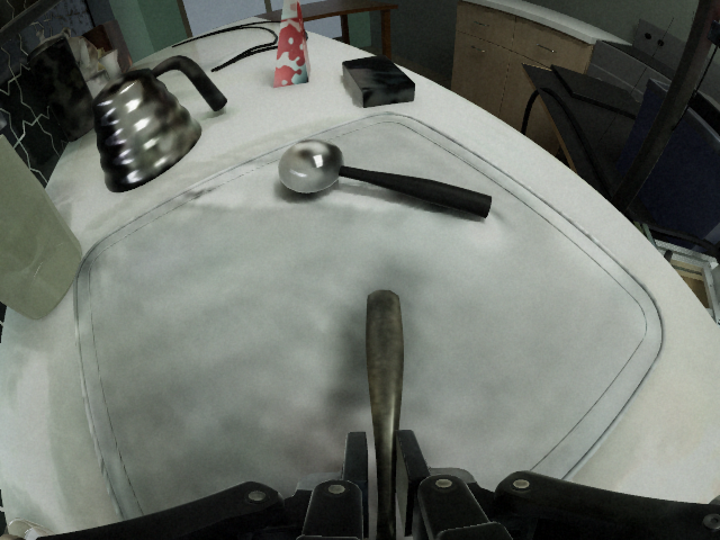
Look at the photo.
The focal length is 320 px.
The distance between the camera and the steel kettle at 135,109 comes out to 10.1 inches.
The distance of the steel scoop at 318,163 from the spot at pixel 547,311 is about 7.5 inches.
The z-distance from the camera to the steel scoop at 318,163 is 8.9 inches.
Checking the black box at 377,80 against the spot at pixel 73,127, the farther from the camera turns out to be the spot at pixel 73,127.
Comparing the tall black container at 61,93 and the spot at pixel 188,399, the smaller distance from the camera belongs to the spot at pixel 188,399.
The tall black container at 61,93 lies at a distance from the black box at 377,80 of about 25.3 inches.
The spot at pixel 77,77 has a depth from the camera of 15.1 inches.
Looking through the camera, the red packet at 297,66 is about 15.3 inches away.
